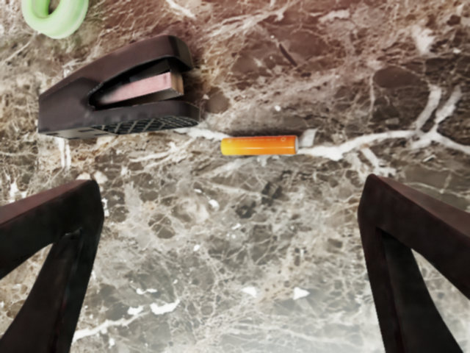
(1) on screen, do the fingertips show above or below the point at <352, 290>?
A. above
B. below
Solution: A.
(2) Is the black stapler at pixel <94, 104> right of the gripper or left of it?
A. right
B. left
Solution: B.
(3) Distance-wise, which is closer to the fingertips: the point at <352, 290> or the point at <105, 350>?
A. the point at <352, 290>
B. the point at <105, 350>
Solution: A.
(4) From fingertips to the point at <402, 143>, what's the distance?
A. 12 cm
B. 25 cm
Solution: A.
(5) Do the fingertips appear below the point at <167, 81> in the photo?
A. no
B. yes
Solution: B.
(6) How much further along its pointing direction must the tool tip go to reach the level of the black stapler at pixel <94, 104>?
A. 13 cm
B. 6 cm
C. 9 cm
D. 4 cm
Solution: A.
